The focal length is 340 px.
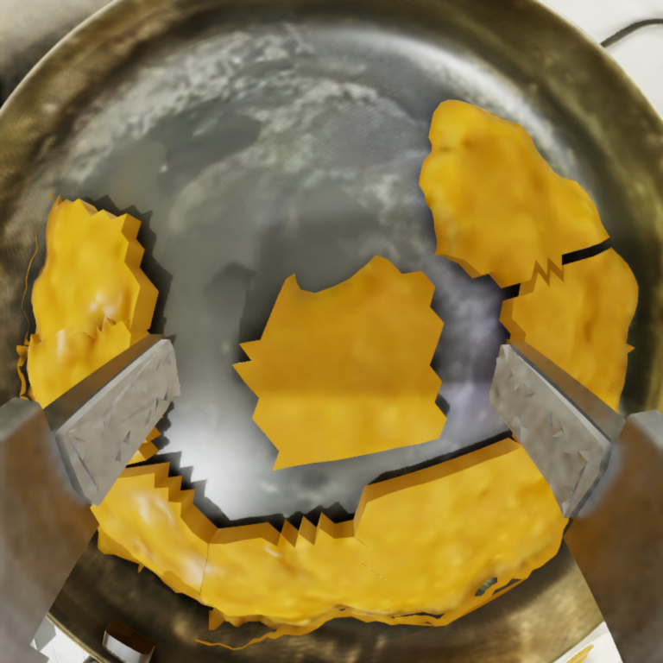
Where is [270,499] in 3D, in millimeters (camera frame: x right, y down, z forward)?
(-20, 56, 103)

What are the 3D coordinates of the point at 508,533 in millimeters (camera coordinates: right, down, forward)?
(60, 68, 90)

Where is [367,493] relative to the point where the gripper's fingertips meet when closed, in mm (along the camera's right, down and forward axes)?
(10, 41, 23)

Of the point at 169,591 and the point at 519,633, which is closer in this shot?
the point at 519,633

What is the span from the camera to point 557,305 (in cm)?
9.0

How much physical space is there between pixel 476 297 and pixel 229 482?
0.336ft

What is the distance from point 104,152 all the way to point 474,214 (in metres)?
0.145

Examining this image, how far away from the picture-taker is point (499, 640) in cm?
7.0

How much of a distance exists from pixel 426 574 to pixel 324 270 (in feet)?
0.352

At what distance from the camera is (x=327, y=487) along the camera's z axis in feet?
0.335

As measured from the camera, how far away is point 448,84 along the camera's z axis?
10.2cm

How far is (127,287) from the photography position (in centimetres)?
9.7

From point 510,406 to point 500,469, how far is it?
42 millimetres

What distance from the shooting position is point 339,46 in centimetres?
10.2

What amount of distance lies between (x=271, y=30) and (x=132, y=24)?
5.7 cm

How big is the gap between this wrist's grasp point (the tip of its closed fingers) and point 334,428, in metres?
0.030

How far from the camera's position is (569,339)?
0.293 feet

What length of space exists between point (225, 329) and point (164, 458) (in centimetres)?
5.2

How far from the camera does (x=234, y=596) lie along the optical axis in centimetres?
9.2

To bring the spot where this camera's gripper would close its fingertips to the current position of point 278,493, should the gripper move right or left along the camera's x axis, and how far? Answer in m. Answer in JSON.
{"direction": "left", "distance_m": 0.018}

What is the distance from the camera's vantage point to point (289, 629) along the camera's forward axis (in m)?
0.092

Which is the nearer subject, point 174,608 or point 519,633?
point 519,633

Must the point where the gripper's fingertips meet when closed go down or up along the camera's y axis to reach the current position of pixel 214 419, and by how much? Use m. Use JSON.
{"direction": "down", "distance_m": 0.020}

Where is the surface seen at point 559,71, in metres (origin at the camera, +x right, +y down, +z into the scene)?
(0.081, -0.092, 0.075)
